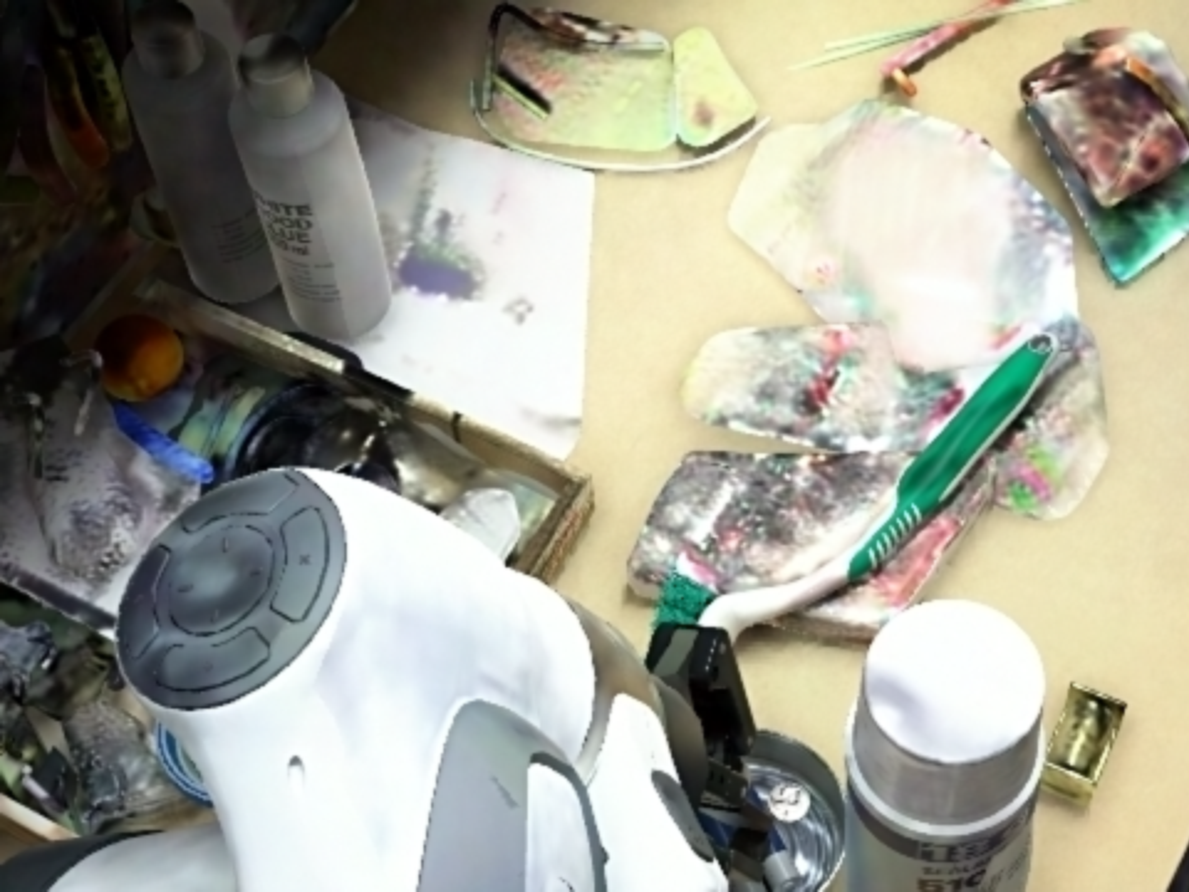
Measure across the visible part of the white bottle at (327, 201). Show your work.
Actual size ≈ 5.1 cm
Endpoints: (262, 223), (368, 188)
Size in pixels = √((368 - 262)² + (223 - 188)²) = 112 px
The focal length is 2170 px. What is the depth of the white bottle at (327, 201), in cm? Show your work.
Distance from the camera = focal length · actual size / size in pixels = 2170 · 5.1 / 112 = 98.8 cm
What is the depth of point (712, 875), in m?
0.649
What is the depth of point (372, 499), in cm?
57.5
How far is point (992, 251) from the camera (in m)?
1.044
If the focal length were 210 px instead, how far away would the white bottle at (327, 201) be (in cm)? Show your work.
Distance from the camera = focal length · actual size / size in pixels = 210 · 5.1 / 112 = 9.6 cm
